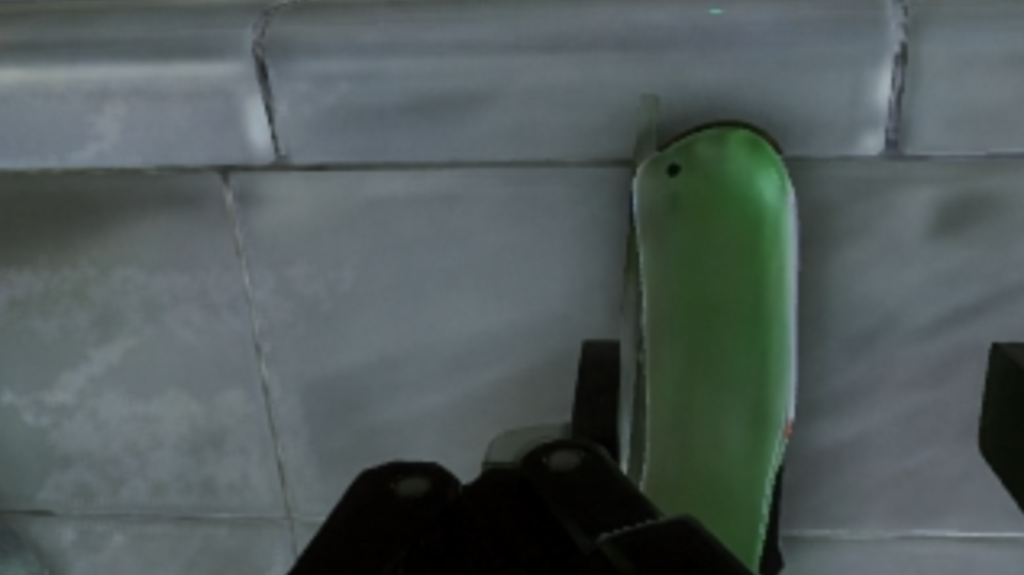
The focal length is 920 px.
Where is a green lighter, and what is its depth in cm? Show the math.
Location: (696, 411)
Edge pixels: (646, 352), (797, 352)
Apparent size = 797 - 646 = 151 px
Actual size ≈ 3.8 cm
Distance = focal length × actual size / apparent size = 920 × 3.8 / 151 = 23.2 cm
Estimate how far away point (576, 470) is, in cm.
11.6
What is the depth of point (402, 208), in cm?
24.7
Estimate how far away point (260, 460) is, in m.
0.280
